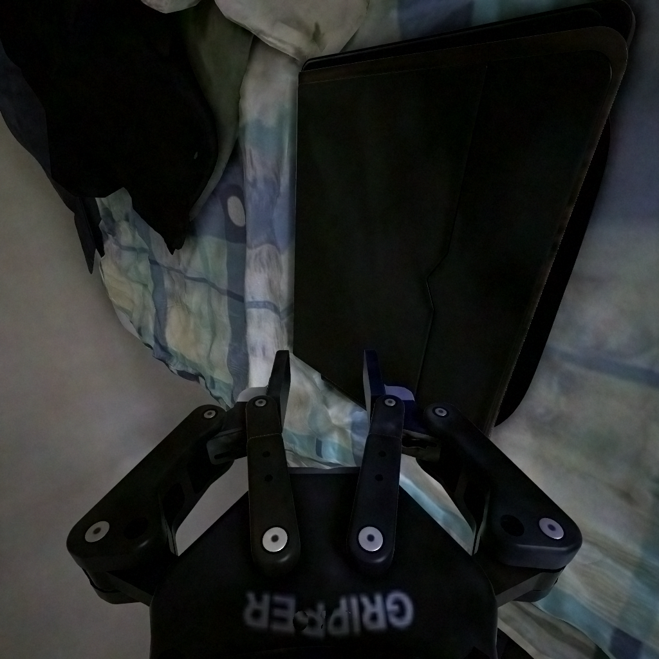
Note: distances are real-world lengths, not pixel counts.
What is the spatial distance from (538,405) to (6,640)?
1.761m

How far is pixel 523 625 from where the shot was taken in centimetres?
27.7

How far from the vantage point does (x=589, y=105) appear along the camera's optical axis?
15.7 centimetres

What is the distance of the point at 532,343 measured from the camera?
0.219 meters

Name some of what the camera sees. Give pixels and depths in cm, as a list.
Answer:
- black tablet [434,174]: 21.9 cm
- green cloth [225,40]: 29.9 cm

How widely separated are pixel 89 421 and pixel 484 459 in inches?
54.21

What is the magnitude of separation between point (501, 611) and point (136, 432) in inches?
51.81

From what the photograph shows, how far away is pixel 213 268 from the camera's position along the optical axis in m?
0.503

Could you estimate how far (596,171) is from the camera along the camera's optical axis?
0.172m

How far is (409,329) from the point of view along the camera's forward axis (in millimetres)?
268

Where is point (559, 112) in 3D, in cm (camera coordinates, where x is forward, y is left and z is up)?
(16.6, -11.2, 10.5)

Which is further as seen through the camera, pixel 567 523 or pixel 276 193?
pixel 276 193

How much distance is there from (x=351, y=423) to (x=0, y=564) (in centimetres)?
140.4

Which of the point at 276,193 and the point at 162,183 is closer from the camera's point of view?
the point at 276,193

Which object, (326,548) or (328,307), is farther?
(328,307)

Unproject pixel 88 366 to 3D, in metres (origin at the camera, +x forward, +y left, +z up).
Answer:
(1.119, 0.788, -0.121)

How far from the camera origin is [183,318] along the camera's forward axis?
643 mm

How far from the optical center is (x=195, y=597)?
0.080 meters
